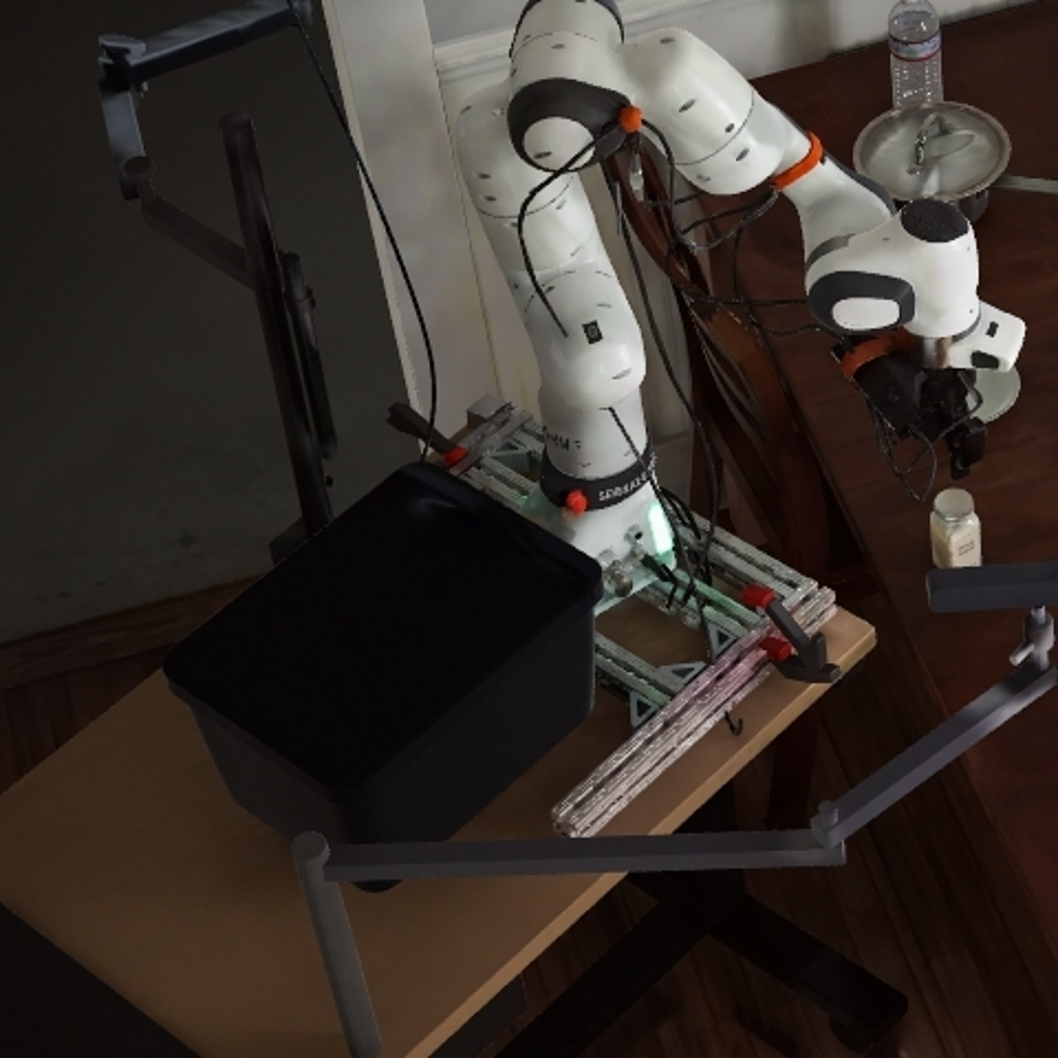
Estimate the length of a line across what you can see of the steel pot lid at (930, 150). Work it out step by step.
Physical size ≈ 19.3 cm
Opposite edges: (853, 154), (1010, 147)
Size in pixels = √((1010 − 853)² + (154 − 147)²) = 157 px
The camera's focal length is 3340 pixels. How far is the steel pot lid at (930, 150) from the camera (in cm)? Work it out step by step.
Depth = focal length × physical size / size in pixels = 3340 × 19.3 / 157 = 410.6 cm
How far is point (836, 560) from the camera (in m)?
4.173
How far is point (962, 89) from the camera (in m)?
4.327
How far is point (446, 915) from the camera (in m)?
3.441
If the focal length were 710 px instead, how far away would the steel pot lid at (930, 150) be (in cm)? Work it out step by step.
Depth = focal length × physical size / size in pixels = 710 × 19.3 / 157 = 87.3 cm
